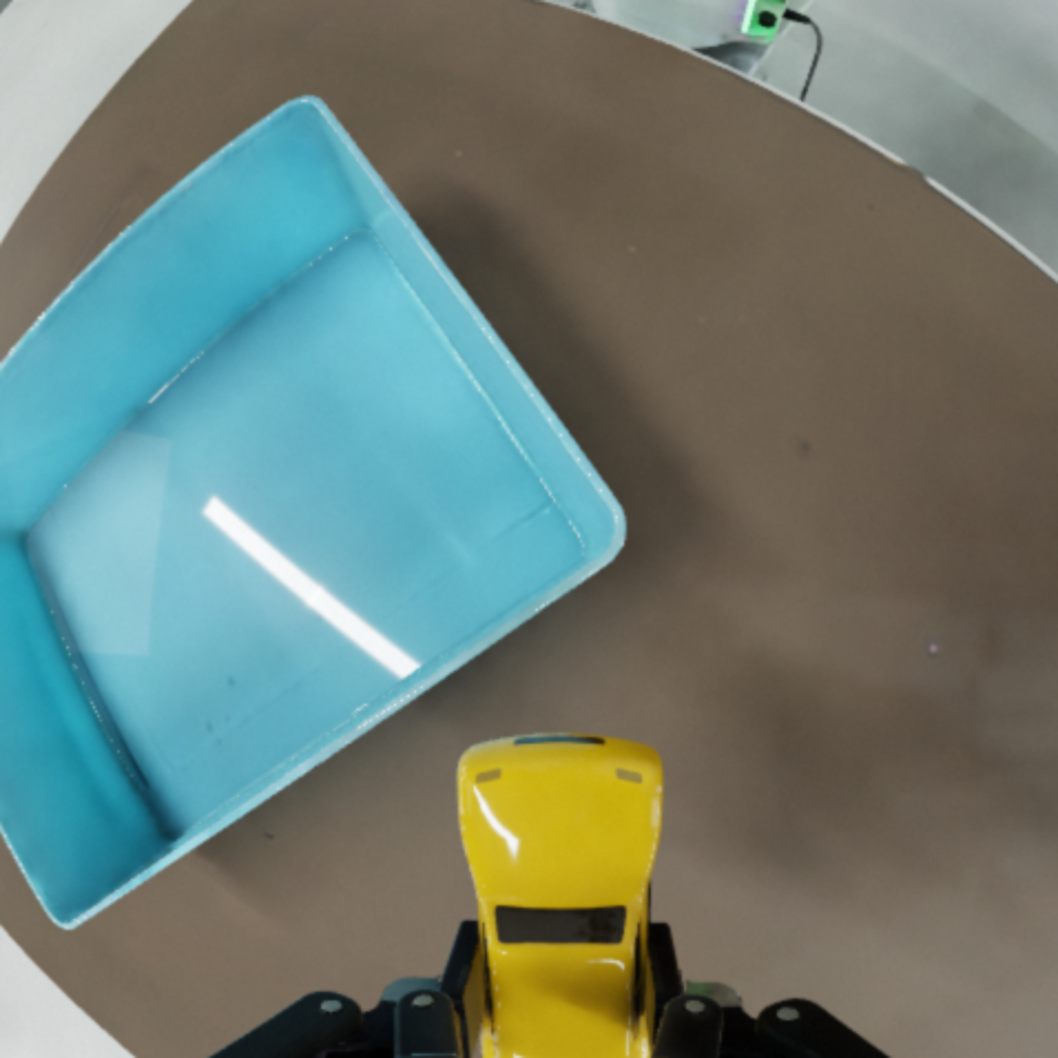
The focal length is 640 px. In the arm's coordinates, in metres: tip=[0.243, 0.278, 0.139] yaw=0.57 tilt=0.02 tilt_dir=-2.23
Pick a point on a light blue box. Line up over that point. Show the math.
Light blue box: at (364, 474)
Spot straight below the gripper: (583, 788)
Offset right in the picture ≈ -0.107 m
Offset up in the picture ≈ 0.150 m
Picture right, in the arm's axes = (cos(yaw), sin(yaw)) = (cos(0.57), sin(0.57)) = (0.842, 0.540)
Picture up, in the arm's axes = (-sin(yaw), cos(yaw)) = (-0.540, 0.842)
Move = offset right * picture right + offset up * picture up = -0.107 * (0.842, 0.540) + 0.150 * (-0.540, 0.842) = (-0.171, 0.069) m
Target = tip + move = (0.243, 0.278) + (-0.171, 0.069) = (0.072, 0.347) m
Distance to move = sqrt((-0.171)^2 + 0.069^2) = 0.184 m
Lined up already (within 0.02 m)? 0.184 >= 0.02, so no
